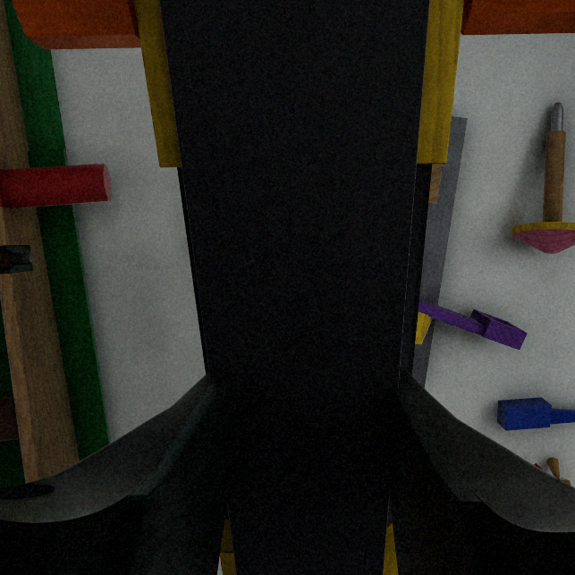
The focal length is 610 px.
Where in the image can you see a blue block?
(521, 408)

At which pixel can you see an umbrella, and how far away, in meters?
(536,235), 0.306 meters

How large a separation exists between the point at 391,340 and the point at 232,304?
31 mm

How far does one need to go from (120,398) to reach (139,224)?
95mm

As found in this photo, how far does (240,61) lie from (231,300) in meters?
0.042

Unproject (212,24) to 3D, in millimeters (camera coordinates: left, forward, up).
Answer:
(11, 89, 38)

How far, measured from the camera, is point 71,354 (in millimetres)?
322

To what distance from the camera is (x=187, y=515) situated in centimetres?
9.0

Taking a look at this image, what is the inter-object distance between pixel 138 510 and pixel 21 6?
87mm

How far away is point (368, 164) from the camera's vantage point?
0.324ft

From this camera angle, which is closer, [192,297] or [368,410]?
[368,410]

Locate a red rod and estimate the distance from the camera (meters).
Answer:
(50,190), 0.265 meters

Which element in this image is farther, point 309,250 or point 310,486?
point 310,486

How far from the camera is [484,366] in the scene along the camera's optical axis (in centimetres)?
35.0

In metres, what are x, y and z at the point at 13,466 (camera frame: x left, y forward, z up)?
(0.147, 0.331, -0.096)

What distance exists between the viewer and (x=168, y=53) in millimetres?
92

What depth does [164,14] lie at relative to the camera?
8.9 cm

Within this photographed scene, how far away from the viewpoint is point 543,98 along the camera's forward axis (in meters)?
0.322

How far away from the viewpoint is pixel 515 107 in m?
0.322

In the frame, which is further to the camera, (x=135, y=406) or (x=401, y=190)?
(x=135, y=406)
